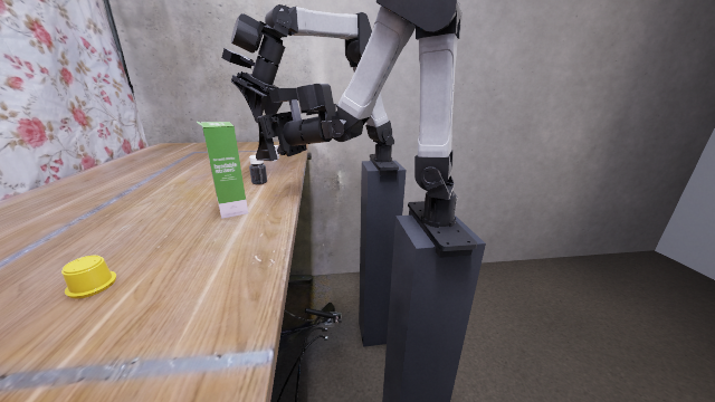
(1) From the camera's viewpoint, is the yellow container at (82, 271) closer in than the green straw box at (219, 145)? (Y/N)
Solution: Y.
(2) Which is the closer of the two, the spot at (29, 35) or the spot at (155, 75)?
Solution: The spot at (29, 35).
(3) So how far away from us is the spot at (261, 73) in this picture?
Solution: 0.709 metres.
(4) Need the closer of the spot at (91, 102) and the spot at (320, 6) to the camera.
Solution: The spot at (91, 102).
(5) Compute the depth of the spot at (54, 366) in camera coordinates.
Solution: 0.289 metres.
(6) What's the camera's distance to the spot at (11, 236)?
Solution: 0.532 metres.
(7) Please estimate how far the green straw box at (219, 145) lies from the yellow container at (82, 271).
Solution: 0.294 metres.
